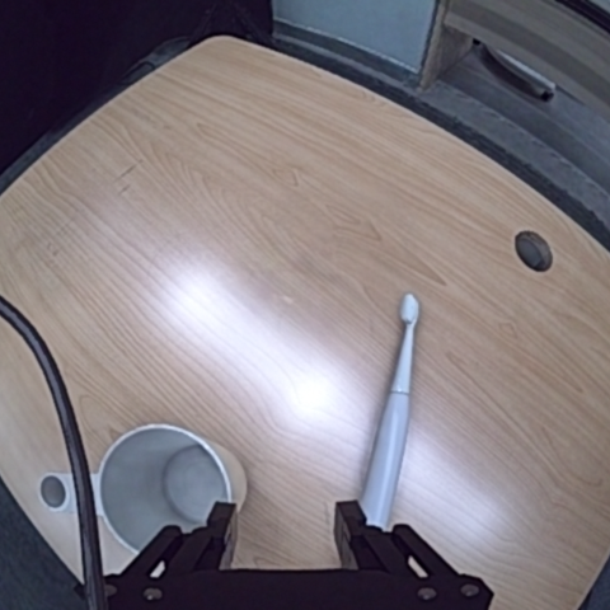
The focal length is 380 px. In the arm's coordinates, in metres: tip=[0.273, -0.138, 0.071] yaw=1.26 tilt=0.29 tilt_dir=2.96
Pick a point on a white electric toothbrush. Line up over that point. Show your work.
White electric toothbrush: at (389, 470)
Going straight down, the gripper lands at: (290, 487)
Gap right in the image: about 0.069 m
Gap up in the image: about 0.011 m
Image right, in the arm's axes = (cos(yaw), sin(yaw)) = (cos(1.26), sin(1.26)) = (0.306, 0.952)
Image up, in the arm's axes = (-sin(yaw), cos(yaw)) = (-0.952, 0.306)
Move = gap right * image right + gap up * image up = 0.069 * (0.306, 0.952) + 0.011 * (-0.952, 0.306) = (0.011, 0.069) m
Target = tip + move = (0.273, -0.138) + (0.011, 0.069) = (0.284, -0.069) m
Length of the move = sqrt(0.011^2 + 0.069^2) = 0.070 m
Lined up before moving (within 0.02 m)? 0.070 >= 0.02, so no
